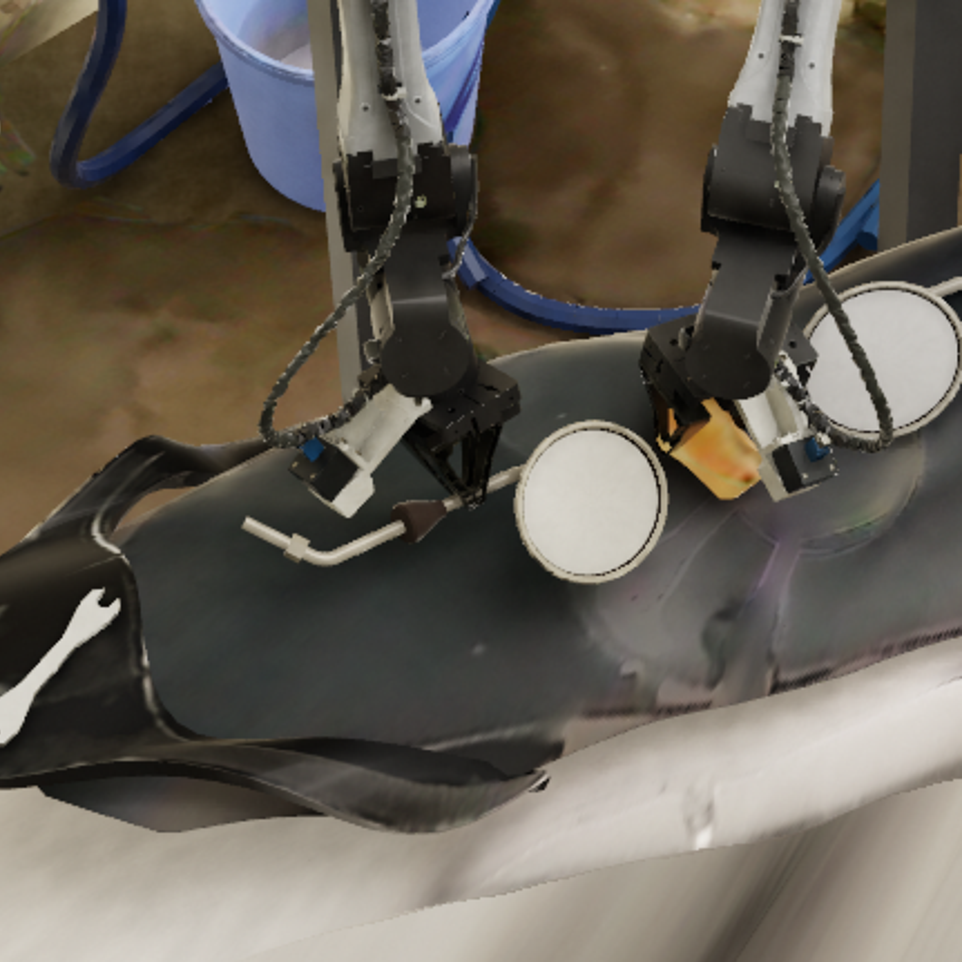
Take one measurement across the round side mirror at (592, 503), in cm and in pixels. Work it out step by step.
Physical size ≈ 10.4 cm
Edges: (547, 440), (635, 564)
Size in the image = sqrt((635 - 547)^2 + (564 - 440)^2) = 152 px
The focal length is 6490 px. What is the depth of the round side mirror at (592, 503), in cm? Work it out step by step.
Distance = focal length * physical size / size in the image = 6490 * 10.4 / 152 = 444.1 cm
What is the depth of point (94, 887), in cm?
431.1
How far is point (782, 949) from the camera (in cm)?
433.7
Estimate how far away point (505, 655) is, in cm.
425.2
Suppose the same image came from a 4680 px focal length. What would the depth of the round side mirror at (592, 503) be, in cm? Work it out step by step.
Distance = focal length * physical size / size in the image = 4680 * 10.4 / 152 = 320.2 cm
